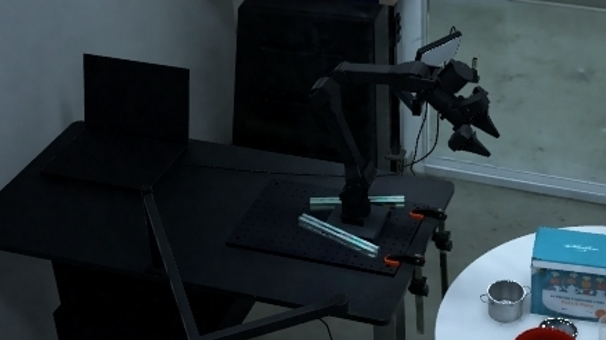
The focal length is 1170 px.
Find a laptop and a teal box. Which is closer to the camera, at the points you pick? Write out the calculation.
Laptop: at (152, 136), depth: about 340.5 cm
Teal box: at (583, 289), depth: about 291.5 cm
Compare the depths: 291.5 < 340.5
Closer to the camera: teal box
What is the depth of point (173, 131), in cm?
338.1
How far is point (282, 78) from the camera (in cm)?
419.5
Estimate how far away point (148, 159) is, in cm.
331.3
